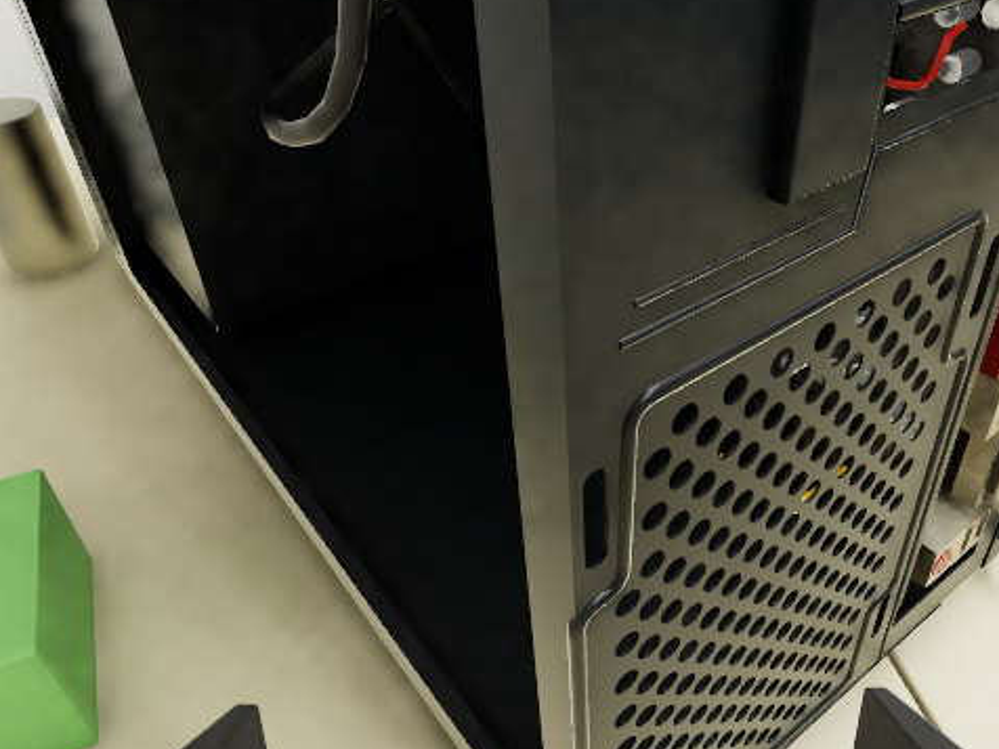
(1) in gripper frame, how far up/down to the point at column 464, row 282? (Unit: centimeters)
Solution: 4.2 cm down
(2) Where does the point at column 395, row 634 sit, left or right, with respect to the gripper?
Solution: left
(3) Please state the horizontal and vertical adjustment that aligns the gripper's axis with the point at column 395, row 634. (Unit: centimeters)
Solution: 5.3 cm to the left, then 8.3 cm down
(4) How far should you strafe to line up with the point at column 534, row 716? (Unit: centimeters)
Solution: 0.9 cm to the left
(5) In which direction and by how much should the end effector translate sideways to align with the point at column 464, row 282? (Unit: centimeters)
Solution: 5.5 cm to the left
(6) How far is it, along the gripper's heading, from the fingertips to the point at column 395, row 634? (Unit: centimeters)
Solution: 11.1 cm
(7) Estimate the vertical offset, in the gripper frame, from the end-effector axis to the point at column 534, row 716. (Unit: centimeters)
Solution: 9.7 cm down
